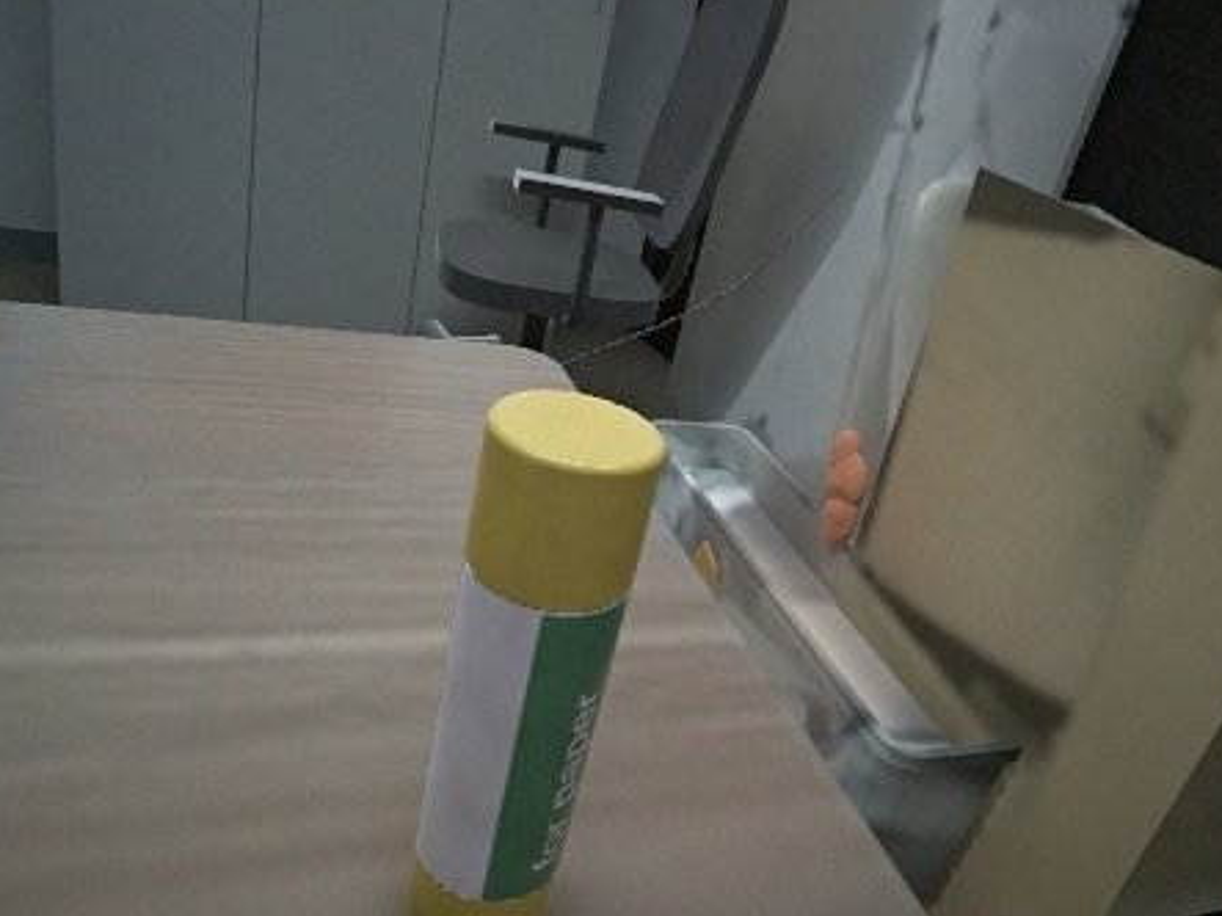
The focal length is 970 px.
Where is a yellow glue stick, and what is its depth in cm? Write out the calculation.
Position in the image: (503, 779)
Endpoints: (430, 752), (581, 780)
Size in the image = √((581 - 430)² + (780 - 752)²) = 154 px
True size ≈ 2.6 cm
Distance from the camera = focal length × true size / size in the image = 970 × 2.6 / 154 = 16.4 cm
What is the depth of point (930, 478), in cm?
122.3
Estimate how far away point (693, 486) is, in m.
1.464
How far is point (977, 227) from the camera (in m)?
1.164
